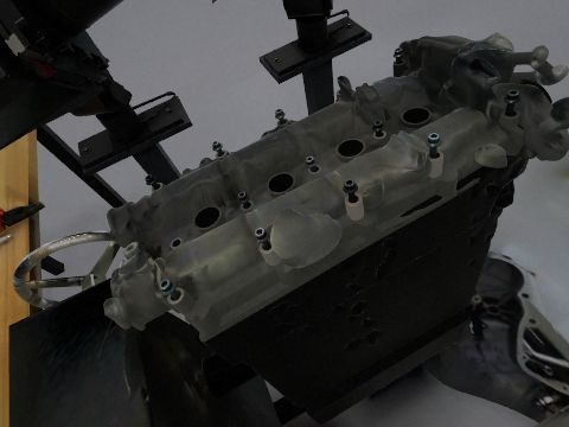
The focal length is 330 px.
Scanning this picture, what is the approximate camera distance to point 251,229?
0.944ft

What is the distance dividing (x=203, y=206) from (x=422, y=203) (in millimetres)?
217

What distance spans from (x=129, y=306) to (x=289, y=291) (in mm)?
132

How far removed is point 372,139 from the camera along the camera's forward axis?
1.172 feet

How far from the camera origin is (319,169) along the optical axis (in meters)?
0.35

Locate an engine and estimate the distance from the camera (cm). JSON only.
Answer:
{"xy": [372, 280], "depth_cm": 35.3}

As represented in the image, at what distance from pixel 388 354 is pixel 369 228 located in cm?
38.5

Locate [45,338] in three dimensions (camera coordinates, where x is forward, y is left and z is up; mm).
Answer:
(397, 286, -150)

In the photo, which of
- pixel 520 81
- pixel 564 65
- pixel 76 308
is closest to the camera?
pixel 564 65

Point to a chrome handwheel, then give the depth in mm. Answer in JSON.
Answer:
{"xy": [108, 259], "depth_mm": 479}

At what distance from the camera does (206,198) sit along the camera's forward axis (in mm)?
347

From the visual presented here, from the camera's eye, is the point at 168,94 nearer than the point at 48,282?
No

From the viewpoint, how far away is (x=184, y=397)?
443mm

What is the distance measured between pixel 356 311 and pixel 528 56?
0.30 m

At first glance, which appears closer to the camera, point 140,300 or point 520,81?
point 140,300

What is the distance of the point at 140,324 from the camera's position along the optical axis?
28.1 cm

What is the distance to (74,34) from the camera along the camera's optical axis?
21.0cm

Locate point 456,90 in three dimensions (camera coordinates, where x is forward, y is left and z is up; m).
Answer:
(0.327, -0.170, 0.121)

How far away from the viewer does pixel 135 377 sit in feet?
1.17
